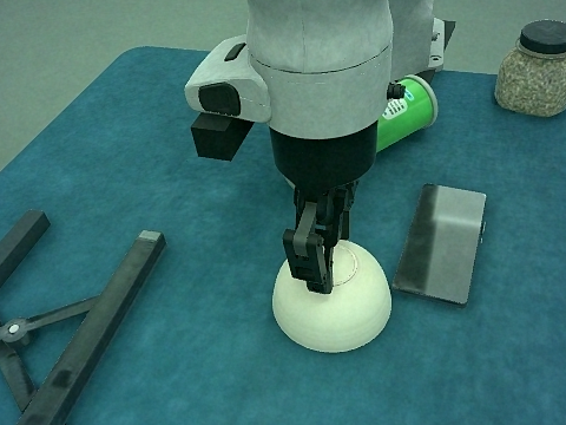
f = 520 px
Q1. How far does the laptop stand @ (x=122, y=294) sit from the jar @ (x=534, y=85)? Tell me briefly.
A1. 55.1 centimeters or so.

Q2. Find the distance between the jar @ (x=534, y=85) and the camera. Tell me briefly.
A2. Roughly 65.1 centimeters.

Q3. Is the black smartphone @ (x=452, y=246) less than 80 centimeters out from the lens? True or false?
A3. true

Q4. Nearer to camera: the laptop stand @ (x=122, y=294), or point (x=311, y=6)? Tell me briefly.
A4. That would be point (x=311, y=6).

Q5. Next: depth of point (x=5, y=365) minus depth of point (x=244, y=108). Tell me briefly.
A5. 15.4 centimeters, approximately.

Q6. How far is the black smartphone @ (x=452, y=246) located from point (x=367, y=97)? Tell me briefly.
A6. About 27.9 centimeters, straight-line.

